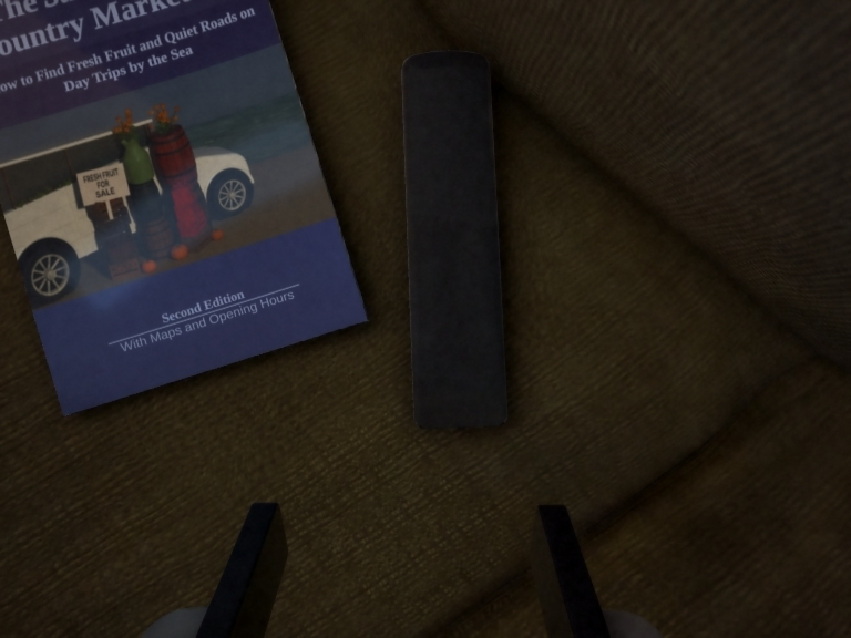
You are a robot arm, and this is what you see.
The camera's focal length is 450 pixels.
For alignment with the black remote control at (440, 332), the direction of travel is right.
Along the gripper's own axes, the point at (708, 205) is offset from the fingertips by 0.120 metres right, 0.066 metres up and 0.094 metres forward.
The point at (770, 340) sits 0.220 metres from the gripper's fingertips.
